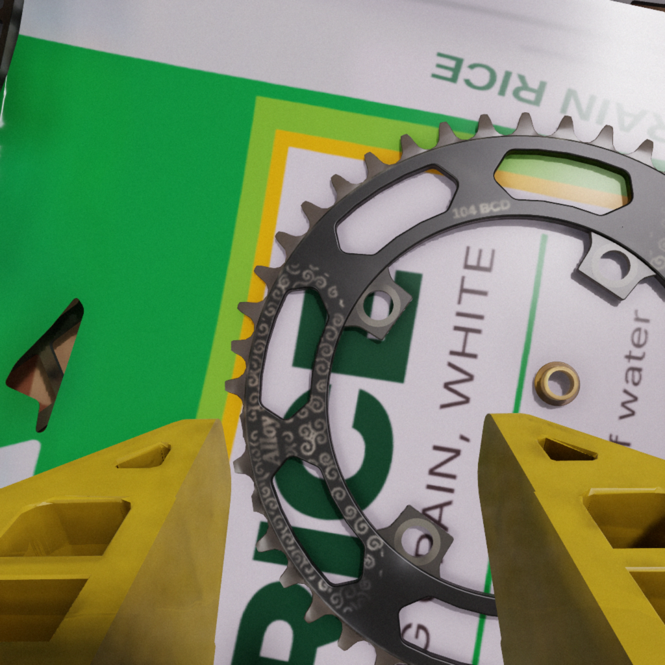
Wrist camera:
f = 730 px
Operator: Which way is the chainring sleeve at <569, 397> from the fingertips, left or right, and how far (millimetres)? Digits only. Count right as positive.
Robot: +64
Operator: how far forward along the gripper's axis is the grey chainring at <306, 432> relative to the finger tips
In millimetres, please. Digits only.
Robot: 82
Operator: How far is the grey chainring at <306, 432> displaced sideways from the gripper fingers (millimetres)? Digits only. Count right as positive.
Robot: -11
